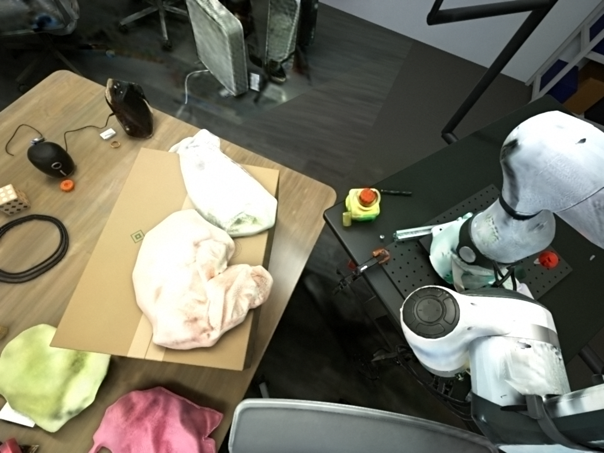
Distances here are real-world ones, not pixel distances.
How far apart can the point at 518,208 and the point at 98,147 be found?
3.990 feet

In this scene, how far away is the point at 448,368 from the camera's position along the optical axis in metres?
0.419

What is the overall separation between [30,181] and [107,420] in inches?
30.40

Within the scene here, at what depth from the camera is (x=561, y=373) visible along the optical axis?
31.4 cm

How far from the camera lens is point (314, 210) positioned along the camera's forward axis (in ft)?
3.261

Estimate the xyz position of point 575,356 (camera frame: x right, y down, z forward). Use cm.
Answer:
(153.5, 72.9, 161.0)

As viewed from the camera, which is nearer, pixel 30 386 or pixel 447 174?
pixel 30 386

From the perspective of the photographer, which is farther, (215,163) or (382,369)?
(382,369)

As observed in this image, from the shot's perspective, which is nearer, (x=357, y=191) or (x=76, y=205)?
(x=357, y=191)

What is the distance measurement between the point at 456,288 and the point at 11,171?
1.346 m

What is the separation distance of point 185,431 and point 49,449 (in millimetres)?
309

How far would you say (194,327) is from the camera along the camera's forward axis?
20.29 inches

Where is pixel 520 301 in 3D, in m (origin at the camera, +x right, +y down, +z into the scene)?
(0.270, 0.093, 0.355)

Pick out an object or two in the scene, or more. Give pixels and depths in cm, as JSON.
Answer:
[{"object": "pale pink cloth", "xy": [173, 277], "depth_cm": 53.6}, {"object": "small black round speaker", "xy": [54, 156], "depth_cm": 87.1}, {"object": "white cloth", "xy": [225, 195], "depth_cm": 64.1}, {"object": "large dark angular speaker", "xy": [126, 106], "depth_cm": 94.1}]

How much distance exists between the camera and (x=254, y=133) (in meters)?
2.030

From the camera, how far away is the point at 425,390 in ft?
4.763

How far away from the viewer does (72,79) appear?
1124 millimetres

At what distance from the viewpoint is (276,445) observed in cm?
43.5
